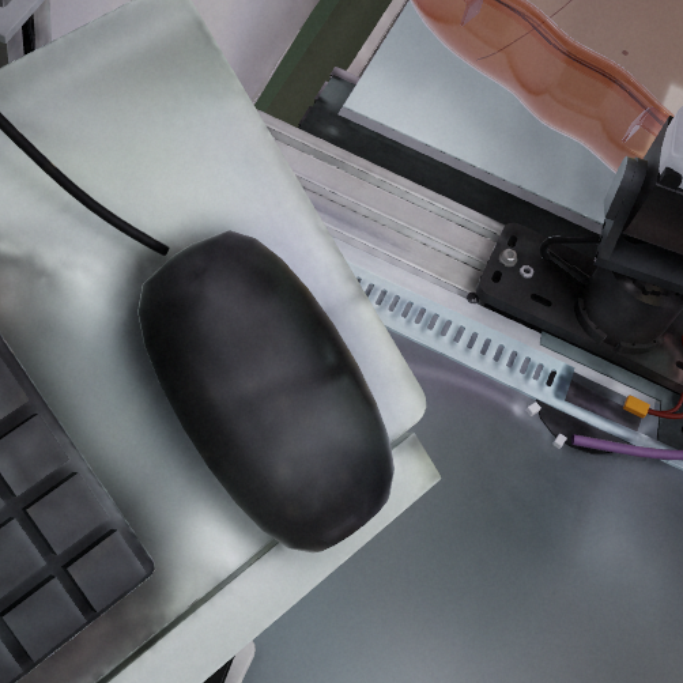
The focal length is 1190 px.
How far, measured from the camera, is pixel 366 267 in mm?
845

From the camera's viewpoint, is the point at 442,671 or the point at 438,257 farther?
the point at 438,257

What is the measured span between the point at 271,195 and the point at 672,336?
20.07 inches

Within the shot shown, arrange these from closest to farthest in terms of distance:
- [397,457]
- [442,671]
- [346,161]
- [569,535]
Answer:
[397,457]
[442,671]
[569,535]
[346,161]

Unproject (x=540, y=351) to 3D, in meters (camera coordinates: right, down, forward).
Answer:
(0.139, 0.007, 0.831)

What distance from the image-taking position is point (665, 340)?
0.836 metres

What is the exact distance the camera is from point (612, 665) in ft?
2.388

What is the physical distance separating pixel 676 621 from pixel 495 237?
0.304 meters

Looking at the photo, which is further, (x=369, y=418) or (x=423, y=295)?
(x=423, y=295)

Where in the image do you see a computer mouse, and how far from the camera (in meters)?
[225,372], 0.349 meters

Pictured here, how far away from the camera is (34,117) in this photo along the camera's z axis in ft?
1.195

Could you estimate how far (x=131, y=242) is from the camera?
0.376 metres

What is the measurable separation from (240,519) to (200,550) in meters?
0.016

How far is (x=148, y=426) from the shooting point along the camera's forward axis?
37.3 cm

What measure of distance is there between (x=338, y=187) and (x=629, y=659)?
385 mm

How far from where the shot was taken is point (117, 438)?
0.368 m

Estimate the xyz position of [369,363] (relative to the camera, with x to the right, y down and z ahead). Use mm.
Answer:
(10, 8, 413)

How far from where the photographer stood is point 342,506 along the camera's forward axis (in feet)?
1.198
